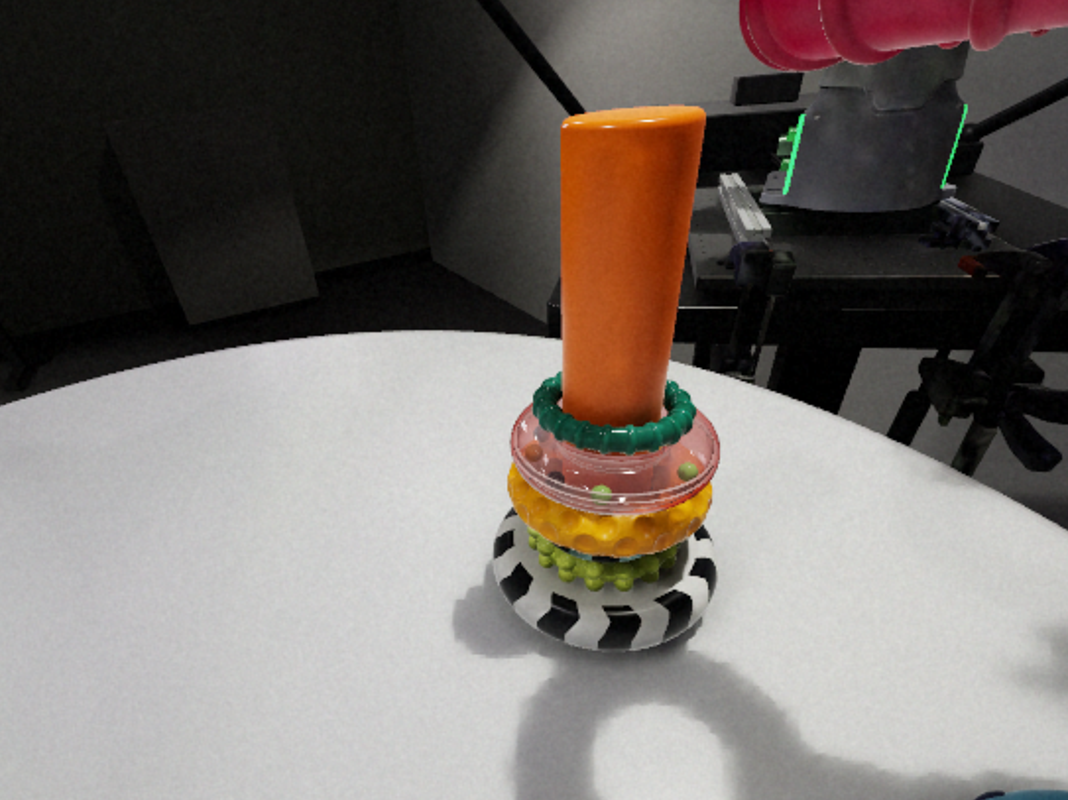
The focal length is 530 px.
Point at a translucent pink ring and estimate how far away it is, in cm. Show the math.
Pixel: (591, 492)
Opposite edges: (511, 457), (717, 464)
Size in pixels = √((717 − 511)² + (464 − 457)²) = 206 px
True size ≈ 7.6 cm
Distance = focal length × true size / size in pixels = 530 × 7.6 / 206 = 19.6 cm
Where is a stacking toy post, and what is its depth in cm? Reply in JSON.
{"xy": [650, 162], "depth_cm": 14.3}
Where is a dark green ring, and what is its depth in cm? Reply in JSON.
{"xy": [677, 427], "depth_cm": 19.2}
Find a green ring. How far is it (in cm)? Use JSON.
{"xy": [630, 572], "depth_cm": 22.0}
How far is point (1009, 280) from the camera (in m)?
0.44
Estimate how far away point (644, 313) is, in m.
0.17
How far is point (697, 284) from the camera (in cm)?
54.6
